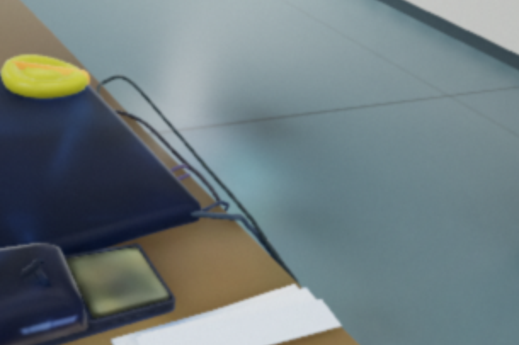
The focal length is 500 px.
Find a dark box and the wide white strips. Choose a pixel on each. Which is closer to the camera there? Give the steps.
Dark box: pixel (14, 282), depth ≈ 34.3 cm
Wide white strips: pixel (247, 337), depth ≈ 39.9 cm
Comparison: 34.3 < 39.9
Closer to the camera: dark box
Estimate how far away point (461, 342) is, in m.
1.607
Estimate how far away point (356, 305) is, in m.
1.620
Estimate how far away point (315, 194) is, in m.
2.087
